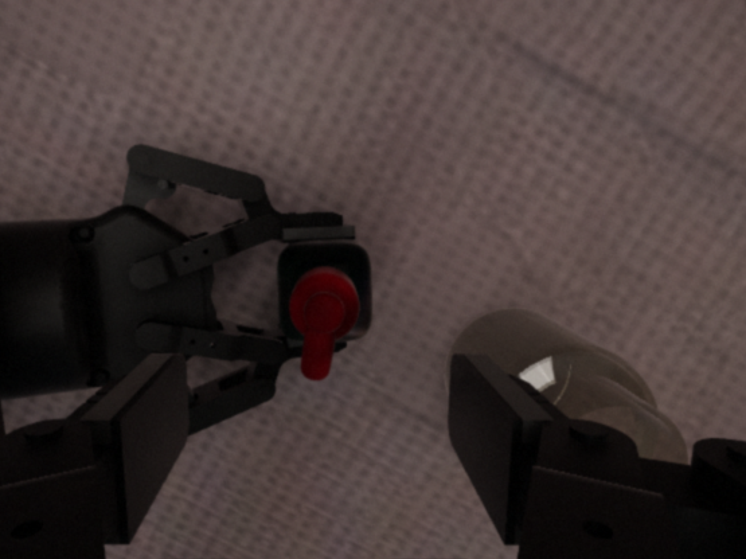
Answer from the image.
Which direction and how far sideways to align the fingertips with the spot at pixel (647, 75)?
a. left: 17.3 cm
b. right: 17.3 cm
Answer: b.
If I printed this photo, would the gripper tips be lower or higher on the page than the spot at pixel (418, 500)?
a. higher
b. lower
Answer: a.
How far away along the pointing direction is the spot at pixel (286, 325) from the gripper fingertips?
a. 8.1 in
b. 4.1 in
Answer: b.
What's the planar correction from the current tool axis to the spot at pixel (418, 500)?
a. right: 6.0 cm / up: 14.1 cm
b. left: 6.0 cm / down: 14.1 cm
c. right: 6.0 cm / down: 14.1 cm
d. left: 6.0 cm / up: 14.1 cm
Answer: c.
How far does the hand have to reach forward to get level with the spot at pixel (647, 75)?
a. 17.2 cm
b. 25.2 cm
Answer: a.
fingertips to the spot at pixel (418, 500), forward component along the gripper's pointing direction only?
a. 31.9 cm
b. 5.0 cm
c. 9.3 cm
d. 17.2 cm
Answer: d.
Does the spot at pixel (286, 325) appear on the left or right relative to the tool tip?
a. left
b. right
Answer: a.
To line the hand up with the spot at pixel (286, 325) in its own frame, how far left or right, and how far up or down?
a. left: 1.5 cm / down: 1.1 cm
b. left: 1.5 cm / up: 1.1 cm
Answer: a.
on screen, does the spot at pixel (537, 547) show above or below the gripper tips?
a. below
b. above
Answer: a.
